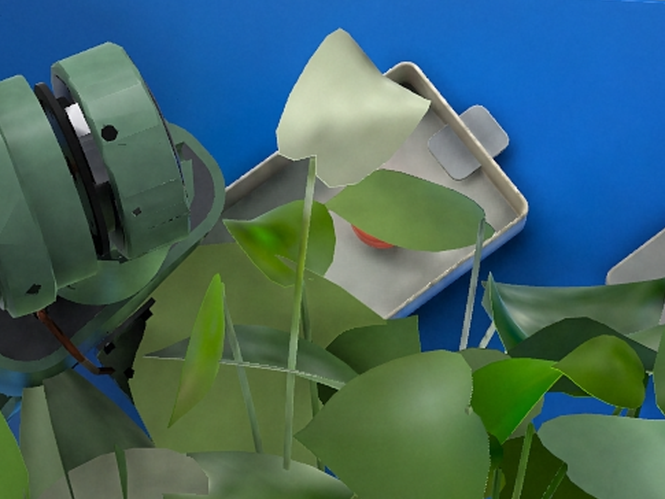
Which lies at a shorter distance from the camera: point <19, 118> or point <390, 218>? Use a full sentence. Looking at point <19, 118> and point <390, 218>, what sits nearer the lens is point <19, 118>.
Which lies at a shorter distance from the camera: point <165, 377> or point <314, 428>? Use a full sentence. Looking at point <165, 377> and point <314, 428>, what sits nearer the lens is point <314, 428>.
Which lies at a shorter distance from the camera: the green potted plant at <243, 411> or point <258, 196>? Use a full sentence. Looking at the green potted plant at <243, 411> and point <258, 196>, what sits nearer the lens is the green potted plant at <243, 411>.
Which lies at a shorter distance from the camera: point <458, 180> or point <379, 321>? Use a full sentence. Looking at point <458, 180> and point <379, 321>, what sits nearer the lens is point <379, 321>.
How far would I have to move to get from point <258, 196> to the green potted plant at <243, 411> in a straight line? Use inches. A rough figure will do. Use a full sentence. The real-world distance between point <258, 196> and the green potted plant at <243, 411> is approximately 9 inches.
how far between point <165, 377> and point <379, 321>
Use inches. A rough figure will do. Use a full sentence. The straight-line distance between point <165, 377> and point <379, 321> is 3 inches.
